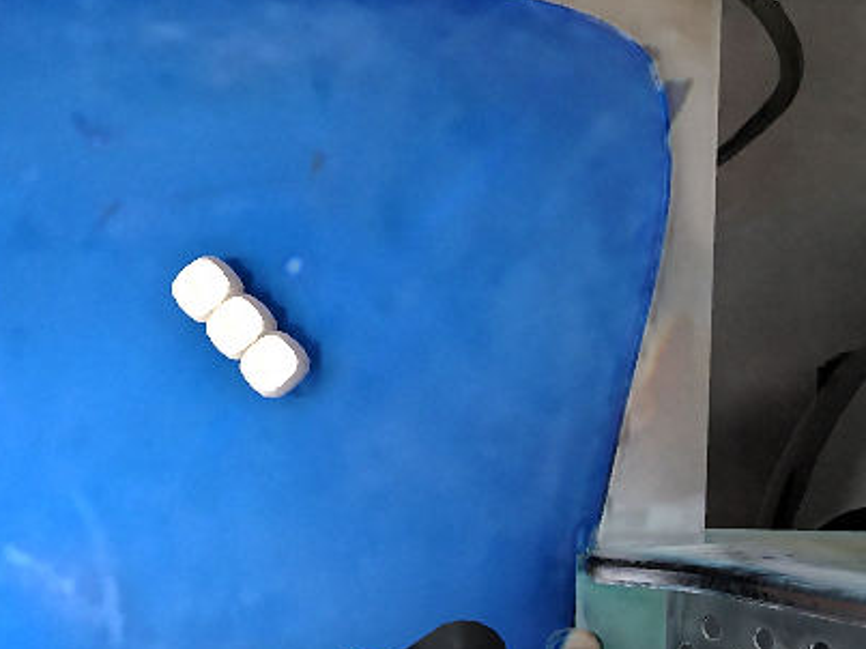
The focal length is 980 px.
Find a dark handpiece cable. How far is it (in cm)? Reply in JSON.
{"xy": [759, 5], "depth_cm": 16.3}
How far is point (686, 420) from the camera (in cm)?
16.7
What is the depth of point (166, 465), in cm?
16.5
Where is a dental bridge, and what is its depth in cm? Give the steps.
Pixel: (231, 334)
Edges: (187, 267), (294, 386)
Size in the image = √((294 − 187)² + (386 − 267)²) = 160 px
True size ≈ 2.5 cm
Distance = focal length × true size / size in the image = 980 × 2.5 / 160 = 15.3 cm
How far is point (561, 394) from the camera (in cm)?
16.4
